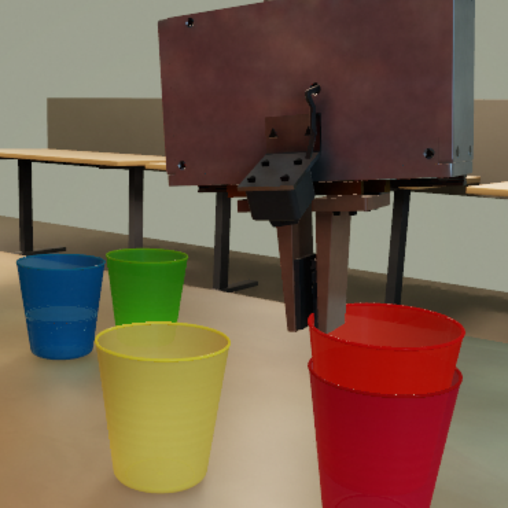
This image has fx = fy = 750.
| width (the blue plastic cup at (69,328)) (millimetres) | 62 |
| camera proximity the orange-red plastic cup at (405,338) vs the green plastic cup at (147,282) | orange-red plastic cup |
| the yellow plastic cup at (158,408) aperture needed (millimetres) | 62 |
